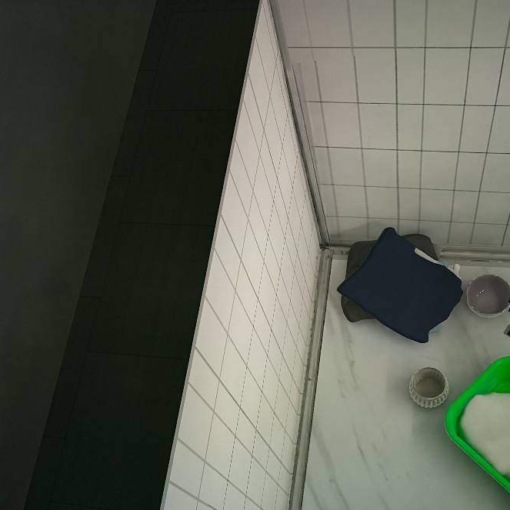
1. What width must the gripper clear to close on the small ribbed round pot? Reply in plain English.
About 0.09 m.
2. How far from the camera would you say the small ribbed round pot is? Reply in plain English.
It's about 1.86 m away.
